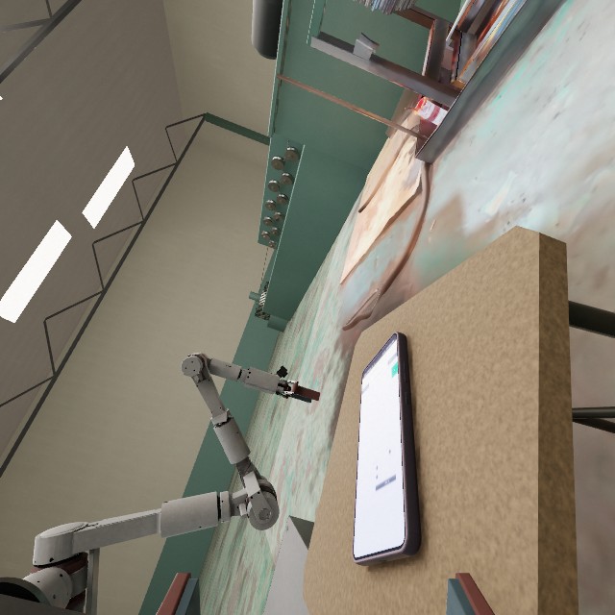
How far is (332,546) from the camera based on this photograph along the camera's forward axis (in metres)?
0.30

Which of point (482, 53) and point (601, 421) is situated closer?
point (601, 421)

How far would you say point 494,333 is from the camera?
183 mm

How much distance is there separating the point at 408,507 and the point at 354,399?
0.608 feet

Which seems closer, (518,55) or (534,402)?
(534,402)

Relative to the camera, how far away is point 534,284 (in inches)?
6.53

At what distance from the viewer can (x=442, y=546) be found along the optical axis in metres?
0.17

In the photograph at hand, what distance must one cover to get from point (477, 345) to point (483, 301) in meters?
0.03

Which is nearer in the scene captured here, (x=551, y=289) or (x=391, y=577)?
(x=551, y=289)

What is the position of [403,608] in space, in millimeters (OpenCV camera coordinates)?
(53, 167, 180)

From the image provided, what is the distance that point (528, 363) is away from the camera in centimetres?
15.3

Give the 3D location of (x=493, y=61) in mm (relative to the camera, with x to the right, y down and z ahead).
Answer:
(688, -912, 1198)

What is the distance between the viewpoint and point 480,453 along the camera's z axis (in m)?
0.16

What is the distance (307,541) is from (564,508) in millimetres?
485

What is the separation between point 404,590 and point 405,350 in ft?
0.51

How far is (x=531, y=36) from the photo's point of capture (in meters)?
1.11

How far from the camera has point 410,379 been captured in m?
0.26
